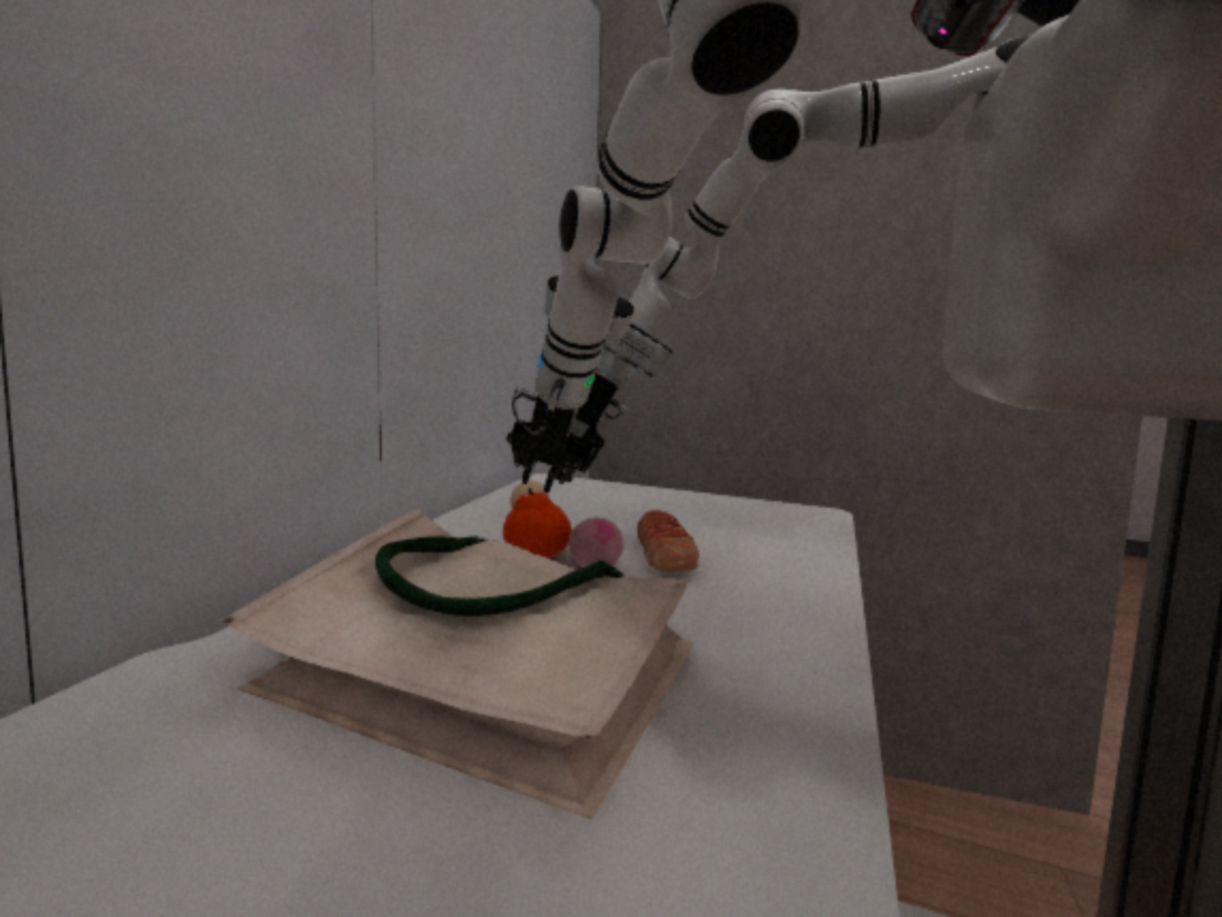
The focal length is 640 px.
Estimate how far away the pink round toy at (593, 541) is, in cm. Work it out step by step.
Physical size ≈ 6.4 cm
Opposite edges: (569, 543), (622, 539)
Size in pixels = sqrt((622 - 569)^2 + (543 - 539)^2) = 53 px
Distance = focal length * physical size / size in pixels = 640 * 6.4 / 53 = 77.3 cm
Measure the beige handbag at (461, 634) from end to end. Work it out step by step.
Physical size ≈ 32.7 cm
Opposite edges: (298, 575), (658, 707)
Size in pixels = sqrt((658 - 298)^2 + (707 - 575)^2) = 383 px
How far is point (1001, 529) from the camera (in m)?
1.390
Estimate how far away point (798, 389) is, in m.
1.471
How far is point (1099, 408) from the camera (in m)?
0.439
